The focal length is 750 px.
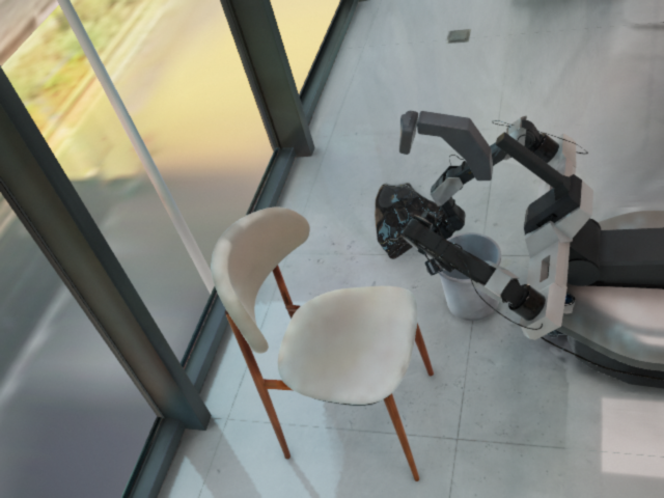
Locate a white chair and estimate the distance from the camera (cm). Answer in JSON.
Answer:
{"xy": [331, 360], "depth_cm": 211.0}

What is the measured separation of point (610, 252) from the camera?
7.356 ft

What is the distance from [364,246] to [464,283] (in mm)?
642

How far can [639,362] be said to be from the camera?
2154 millimetres

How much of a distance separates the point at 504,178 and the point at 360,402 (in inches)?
58.32

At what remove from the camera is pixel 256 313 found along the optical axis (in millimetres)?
2920

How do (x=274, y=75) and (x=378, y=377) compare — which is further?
(x=274, y=75)

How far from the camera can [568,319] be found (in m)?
2.269

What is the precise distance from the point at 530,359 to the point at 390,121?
1.544 metres

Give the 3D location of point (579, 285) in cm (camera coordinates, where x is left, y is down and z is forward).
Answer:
(-75.1, 11.2, 227.2)

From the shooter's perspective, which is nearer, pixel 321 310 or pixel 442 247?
pixel 442 247

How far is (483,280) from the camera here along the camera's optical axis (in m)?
2.016

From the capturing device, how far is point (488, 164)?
212.3 centimetres

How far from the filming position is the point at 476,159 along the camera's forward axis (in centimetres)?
211.9

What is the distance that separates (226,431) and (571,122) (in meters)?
1.988

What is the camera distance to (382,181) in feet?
10.884

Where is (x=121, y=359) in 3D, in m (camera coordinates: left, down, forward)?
(0.662, 0.348, 2.359)
